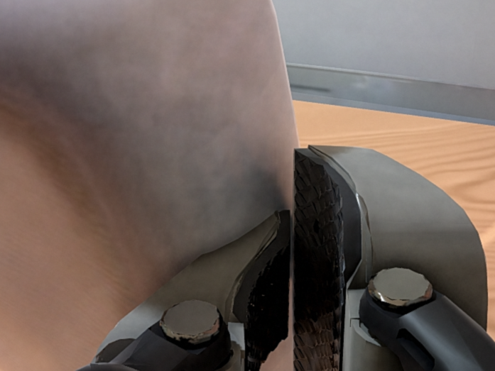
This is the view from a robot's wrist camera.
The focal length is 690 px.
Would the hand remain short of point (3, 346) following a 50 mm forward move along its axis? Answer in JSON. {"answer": false}
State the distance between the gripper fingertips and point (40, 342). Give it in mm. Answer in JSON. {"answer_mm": 76}
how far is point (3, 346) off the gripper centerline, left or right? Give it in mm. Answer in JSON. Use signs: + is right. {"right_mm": -82}
